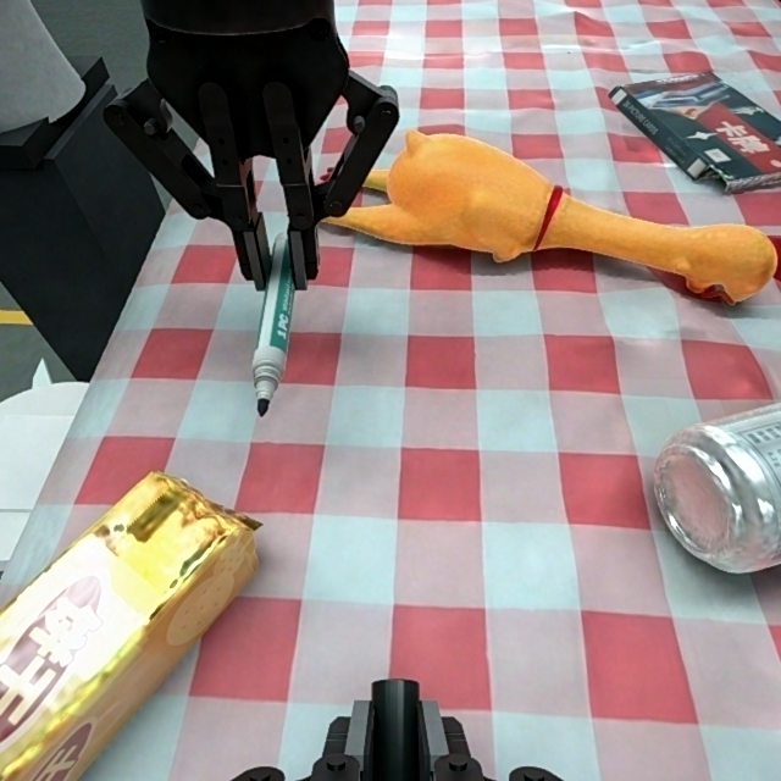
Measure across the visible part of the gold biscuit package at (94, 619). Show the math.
Real size: about 6.4 cm
Endpoints: (40, 572), (163, 679)
Size in pixels = sqrt((163 - 40)^2 + (679 - 572)^2) = 163 px
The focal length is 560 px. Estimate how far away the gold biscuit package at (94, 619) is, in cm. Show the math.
Depth = focal length * real size / size in pixels = 560 * 6.4 / 163 = 22.0 cm
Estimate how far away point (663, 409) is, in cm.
31.0
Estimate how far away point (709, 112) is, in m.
0.48
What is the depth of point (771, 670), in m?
0.23
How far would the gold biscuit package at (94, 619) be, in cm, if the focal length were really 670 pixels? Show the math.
Depth = focal length * real size / size in pixels = 670 * 6.4 / 163 = 26.3 cm
